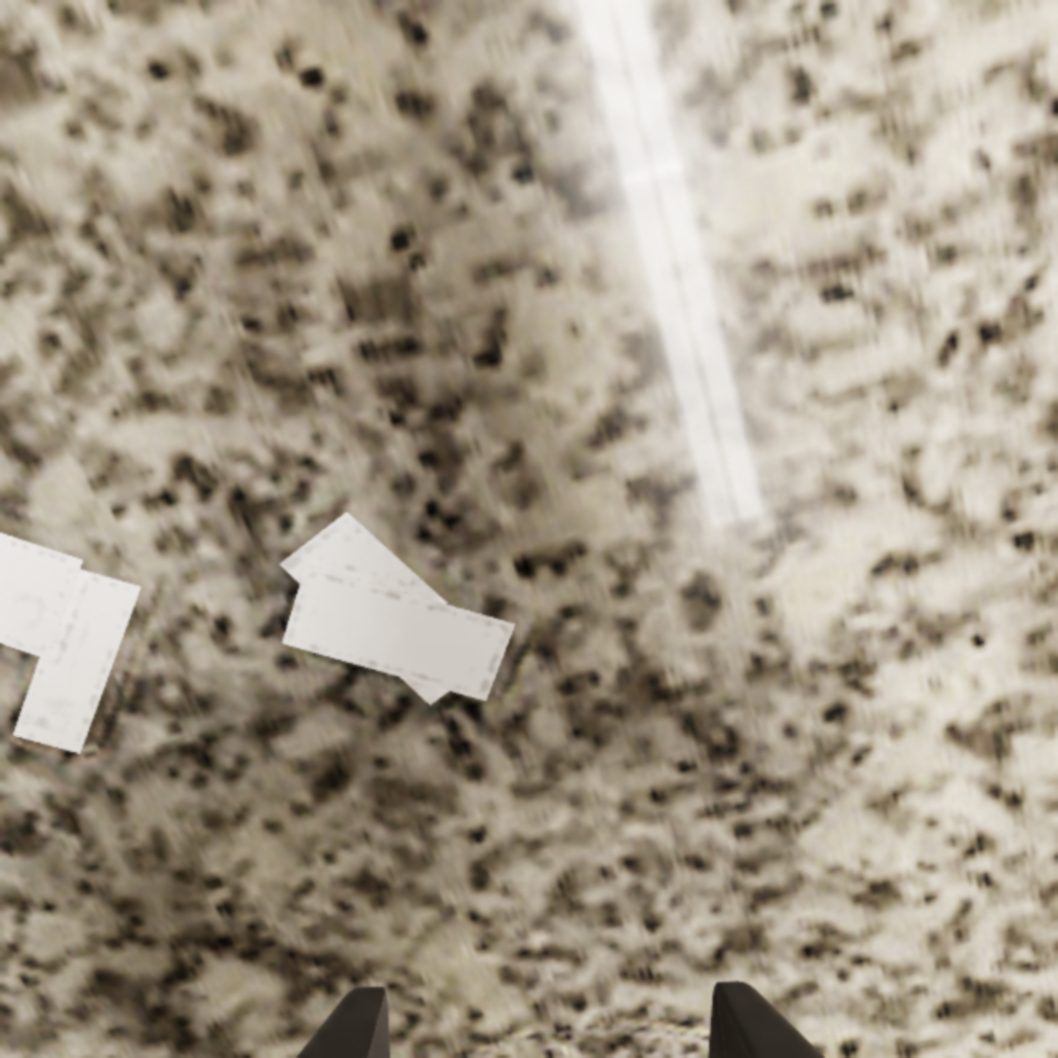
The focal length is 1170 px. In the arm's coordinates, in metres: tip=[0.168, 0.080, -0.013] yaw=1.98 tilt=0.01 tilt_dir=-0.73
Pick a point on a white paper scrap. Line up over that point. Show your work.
White paper scrap: pixel (458, 663)
Spot straight below the gripper: (538, 752)
Offset right in the image ≈ -0.009 m
Offset up in the image ≈ 0.014 m
Image right, in the arm's axes = (cos(yaw), sin(yaw)) = (cos(1.98), sin(1.98)) = (-0.398, 0.917)
Image up, in the arm's axes = (-sin(yaw), cos(yaw)) = (-0.917, -0.398)
Move = offset right × image right + offset up × image up = -0.009 × (-0.398, 0.917) + 0.014 × (-0.917, -0.398) = (-0.009, -0.014) m
Target = tip + move = (0.168, 0.080) + (-0.009, -0.014) = (0.159, 0.066) m
Distance to move = √((-0.009)² + (-0.014)²) = 0.017 m
Lined up to begin with (within 0.02 m)? 0.017 < 0.02, so yes
